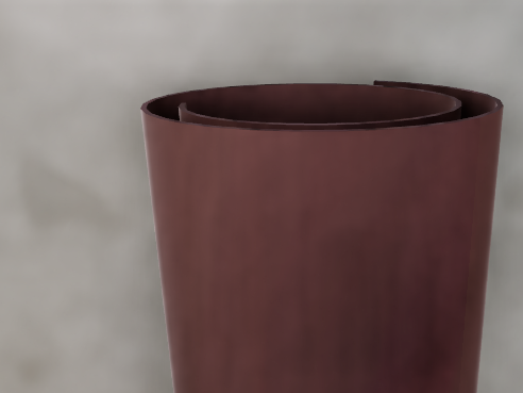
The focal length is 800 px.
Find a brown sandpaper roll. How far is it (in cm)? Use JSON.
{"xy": [337, 337], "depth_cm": 11.6}
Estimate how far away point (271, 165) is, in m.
0.105
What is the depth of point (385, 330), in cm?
11.6
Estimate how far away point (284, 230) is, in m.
0.109
